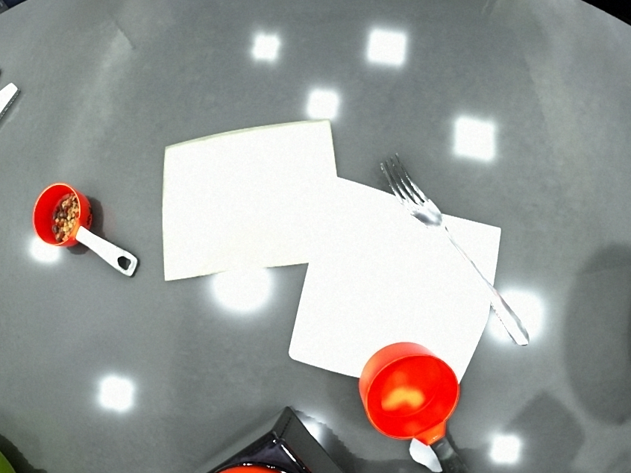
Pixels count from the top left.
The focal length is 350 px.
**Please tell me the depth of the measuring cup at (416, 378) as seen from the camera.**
It's 0.257 m away.

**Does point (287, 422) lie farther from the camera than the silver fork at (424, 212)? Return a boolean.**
False

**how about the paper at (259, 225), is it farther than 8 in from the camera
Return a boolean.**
True

